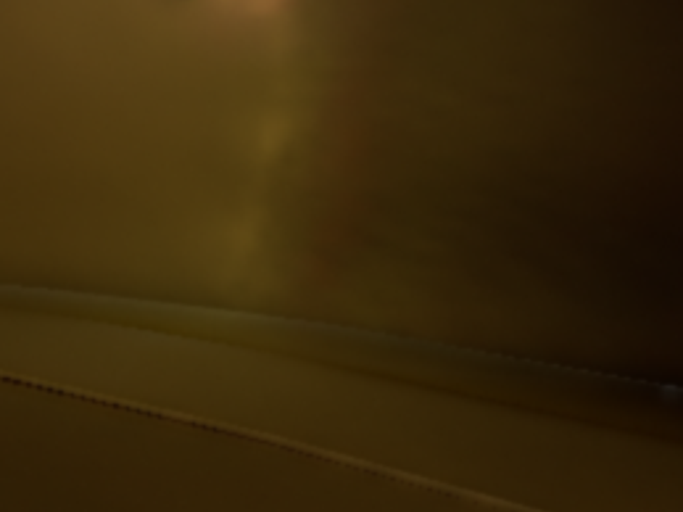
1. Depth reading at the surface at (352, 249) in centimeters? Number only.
10.3
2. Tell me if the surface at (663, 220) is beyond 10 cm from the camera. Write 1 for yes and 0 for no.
0
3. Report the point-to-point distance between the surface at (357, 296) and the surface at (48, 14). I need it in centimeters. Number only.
7.2
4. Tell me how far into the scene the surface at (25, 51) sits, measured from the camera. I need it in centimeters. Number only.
11.3
